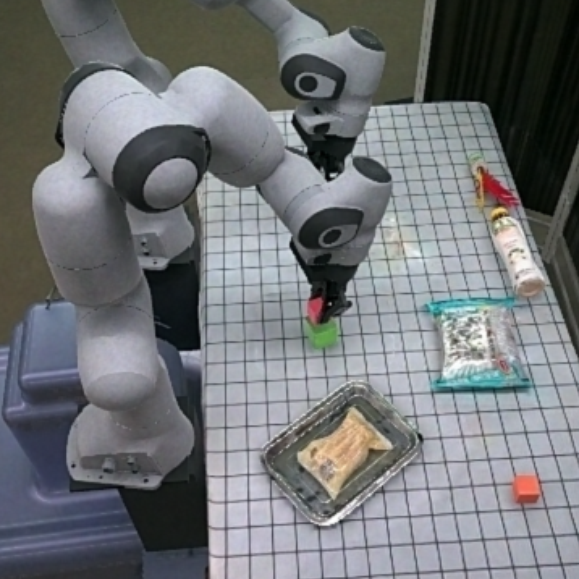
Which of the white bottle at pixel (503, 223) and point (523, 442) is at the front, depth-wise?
point (523, 442)
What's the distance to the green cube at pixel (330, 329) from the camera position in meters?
1.48 metres
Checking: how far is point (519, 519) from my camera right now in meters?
1.28 metres
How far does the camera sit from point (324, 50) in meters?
1.33 metres
